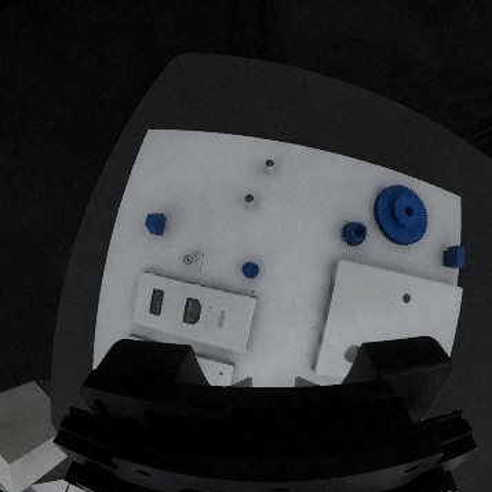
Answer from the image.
**Question:** so is the blue gear at pixel (411, 217) left of the tool tip or what
**Answer:** nope

**Question:** so is the small blue gear at pixel (356, 228) left of the tool tip or what
**Answer:** nope

**Question:** so is the spot at (309, 218) left of the tool tip or what
**Answer:** nope

**Question:** so is the spot at (476, 246) left of the tool tip or what
**Answer:** nope

**Question:** so is the spot at (197, 183) left of the tool tip or what
**Answer:** yep

**Question:** What depth does the camera see the blue gear at pixel (411, 217) at? [cm]
**Answer:** Its depth is about 21.1 cm.

**Question:** what's the forward distance to the small blue gear at pixel (356, 228) from the fingertips along the gripper's pointing direction
[cm]
**Answer:** Looks like 11.3 cm.

